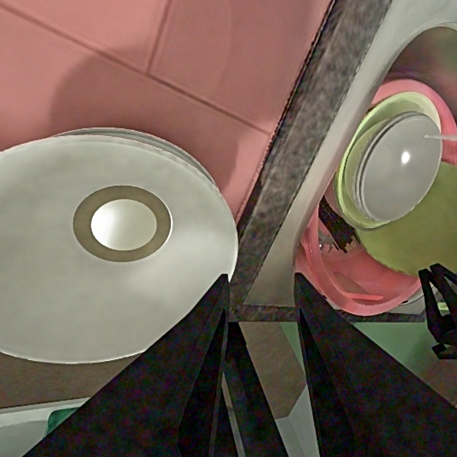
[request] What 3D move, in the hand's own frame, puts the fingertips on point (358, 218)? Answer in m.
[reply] It's 0.170 m right, 0.108 m down and 0.254 m forward.
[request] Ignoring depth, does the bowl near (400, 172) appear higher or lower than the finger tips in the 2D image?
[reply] The bowl near (400, 172) is higher in the 2D image.
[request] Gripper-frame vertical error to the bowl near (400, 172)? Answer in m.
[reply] It's 0.038 m down in the gripper's frame.
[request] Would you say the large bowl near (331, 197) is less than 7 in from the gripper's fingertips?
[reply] No
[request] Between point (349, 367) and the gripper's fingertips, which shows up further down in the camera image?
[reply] Point (349, 367) is further down in the camera image.
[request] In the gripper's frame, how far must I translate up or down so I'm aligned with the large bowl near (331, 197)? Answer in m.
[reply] You'd move 0.064 m down.
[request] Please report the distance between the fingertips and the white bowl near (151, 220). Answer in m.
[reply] Something like 0.097 m.
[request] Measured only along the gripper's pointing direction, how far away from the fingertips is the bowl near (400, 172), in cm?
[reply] About 29.0 cm along the axis.
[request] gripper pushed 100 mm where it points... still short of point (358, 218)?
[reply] Yes
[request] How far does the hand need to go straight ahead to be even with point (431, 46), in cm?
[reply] 24.0 cm more.
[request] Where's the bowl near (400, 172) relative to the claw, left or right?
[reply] That's right.
